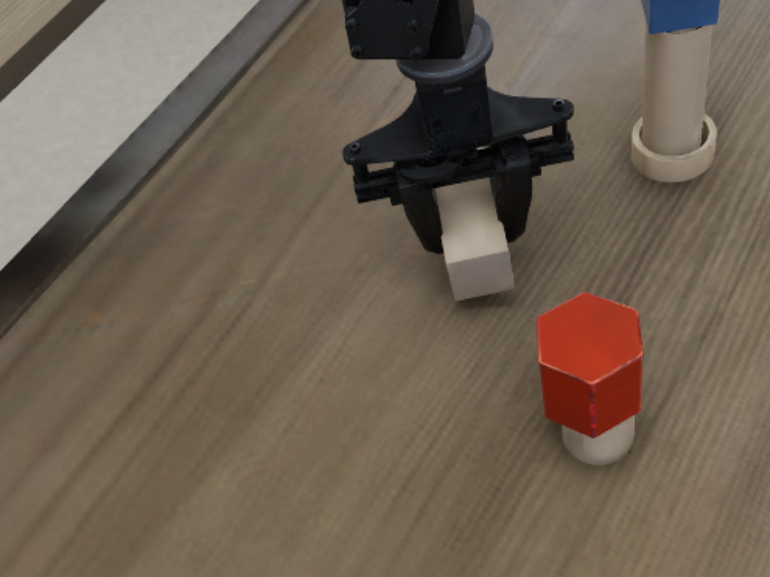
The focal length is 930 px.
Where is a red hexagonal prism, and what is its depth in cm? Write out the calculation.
Position in the image: (610, 361)
Endpoints: (587, 292), (595, 437)
Size in the image = √((595 - 587)² + (437 - 292)²) = 145 px
Physical size ≈ 5.8 cm
Distance from the camera = focal length × physical size / size in the image = 930 × 5.8 / 145 = 37.2 cm
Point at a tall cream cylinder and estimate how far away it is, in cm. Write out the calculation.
Position in the image: (669, 84)
Endpoints: (644, 88), (706, 91)
Size in the image = √((706 - 644)² + (91 - 88)²) = 62 px
Physical size ≈ 2.9 cm
Distance from the camera = focal length × physical size / size in the image = 930 × 2.9 / 62 = 43.5 cm
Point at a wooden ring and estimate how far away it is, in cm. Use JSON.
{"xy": [646, 162], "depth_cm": 48.8}
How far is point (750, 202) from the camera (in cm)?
47.2
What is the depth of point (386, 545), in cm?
40.3
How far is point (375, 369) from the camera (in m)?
0.459
